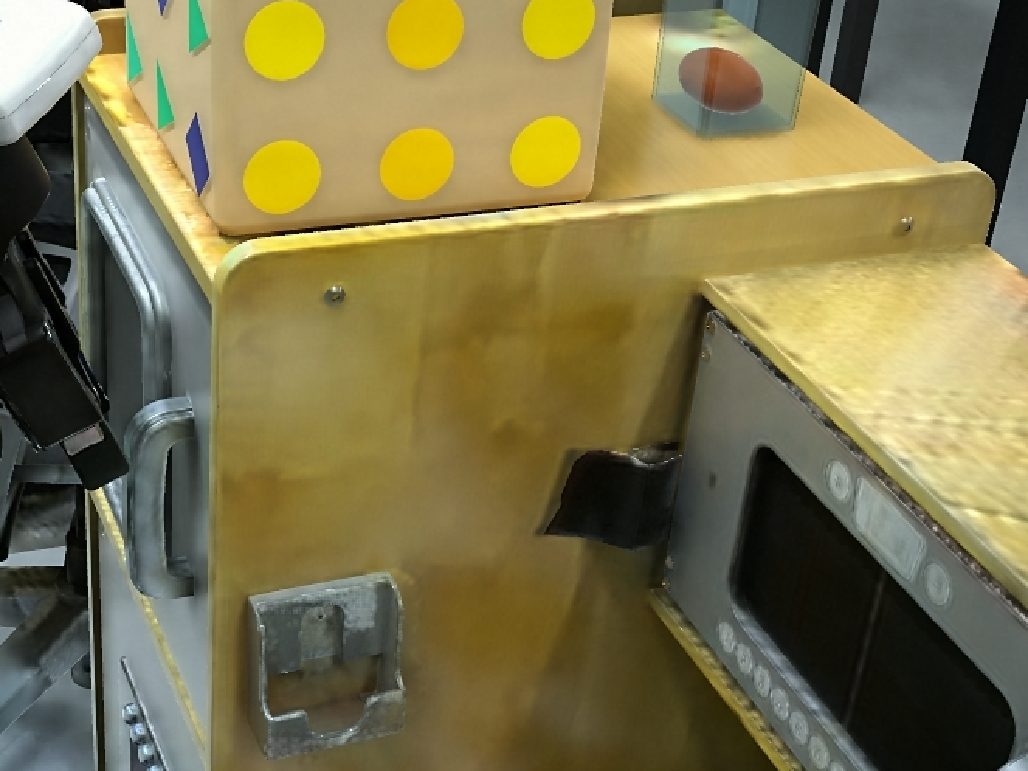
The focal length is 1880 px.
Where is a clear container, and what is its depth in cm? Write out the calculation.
Pixel: (726, 62)
Endpoints: (657, 44), (807, 62)
Apparent span = √((807 − 657)² + (62 − 44)²) = 151 px
Actual span ≈ 7.7 cm
Distance from the camera = focal length × actual span / apparent span = 1880 × 7.7 / 151 = 95.9 cm
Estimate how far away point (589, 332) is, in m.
0.850
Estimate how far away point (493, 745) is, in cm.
96.9
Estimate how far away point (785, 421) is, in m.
0.811
